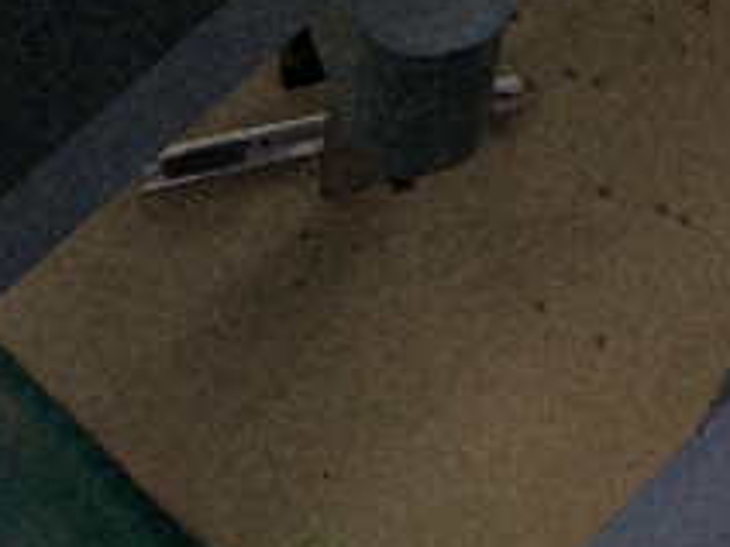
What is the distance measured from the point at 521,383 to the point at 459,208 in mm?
71

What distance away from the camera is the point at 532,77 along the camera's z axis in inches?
80.92

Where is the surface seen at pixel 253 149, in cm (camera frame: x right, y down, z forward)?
(-3.8, -4.2, 201.1)

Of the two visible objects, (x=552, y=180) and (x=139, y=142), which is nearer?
(x=139, y=142)

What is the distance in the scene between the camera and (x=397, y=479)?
1.962 meters

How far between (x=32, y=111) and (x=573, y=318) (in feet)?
3.955

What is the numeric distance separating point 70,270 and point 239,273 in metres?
0.057

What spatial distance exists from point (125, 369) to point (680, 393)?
186mm

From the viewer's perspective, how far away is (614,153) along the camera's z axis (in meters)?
2.044

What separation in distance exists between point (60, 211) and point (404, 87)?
1.008 metres

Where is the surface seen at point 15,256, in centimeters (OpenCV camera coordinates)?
(-4.8, -0.2, 82.8)

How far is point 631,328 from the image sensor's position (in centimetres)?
200.6

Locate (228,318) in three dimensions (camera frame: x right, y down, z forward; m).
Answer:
(-0.045, 0.015, 1.984)

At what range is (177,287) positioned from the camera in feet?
6.518

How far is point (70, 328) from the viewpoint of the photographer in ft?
6.468

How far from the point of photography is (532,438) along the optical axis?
1.978 metres

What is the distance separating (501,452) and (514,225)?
0.090 meters

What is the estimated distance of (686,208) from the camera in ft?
6.677

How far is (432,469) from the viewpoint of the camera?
1.966 metres
